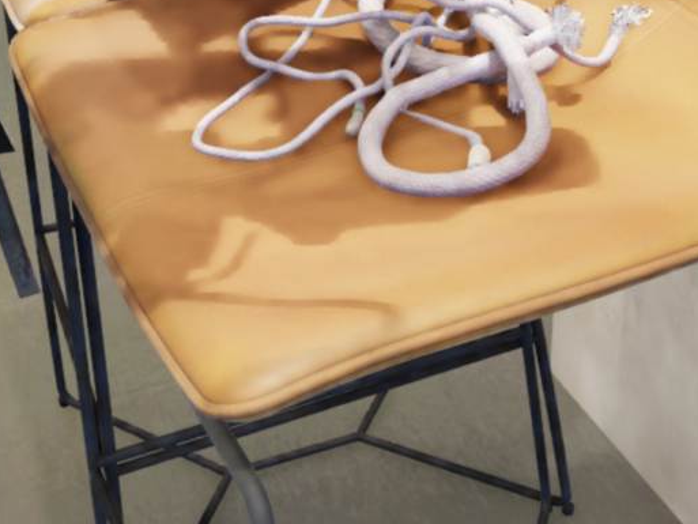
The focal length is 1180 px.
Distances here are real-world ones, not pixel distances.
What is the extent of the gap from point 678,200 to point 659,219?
0.023 m

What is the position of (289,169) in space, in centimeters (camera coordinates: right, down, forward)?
(-3.6, -5.5, 70.6)

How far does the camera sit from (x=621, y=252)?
0.575 meters

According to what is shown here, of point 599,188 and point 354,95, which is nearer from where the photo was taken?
point 599,188

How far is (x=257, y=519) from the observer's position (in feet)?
1.812

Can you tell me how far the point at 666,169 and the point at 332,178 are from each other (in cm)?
18.7

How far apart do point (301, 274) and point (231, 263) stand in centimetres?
4.3

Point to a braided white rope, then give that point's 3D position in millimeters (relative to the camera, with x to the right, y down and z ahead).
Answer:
[562,21], at (130, -147, 734)

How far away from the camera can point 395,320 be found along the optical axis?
1.741ft

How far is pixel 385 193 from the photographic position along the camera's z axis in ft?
2.203

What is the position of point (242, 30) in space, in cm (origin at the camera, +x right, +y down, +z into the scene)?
(-7.1, -15.5, 80.0)

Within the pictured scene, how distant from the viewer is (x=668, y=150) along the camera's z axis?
2.252 feet

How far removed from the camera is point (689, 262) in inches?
22.89

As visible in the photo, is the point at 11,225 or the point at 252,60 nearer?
the point at 252,60

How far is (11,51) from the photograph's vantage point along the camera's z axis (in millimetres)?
820

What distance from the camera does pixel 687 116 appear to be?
0.714m

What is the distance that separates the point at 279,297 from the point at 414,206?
0.121 meters

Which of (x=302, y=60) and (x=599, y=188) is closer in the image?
(x=599, y=188)

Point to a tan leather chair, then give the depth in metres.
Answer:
[286, 296], 0.567 metres
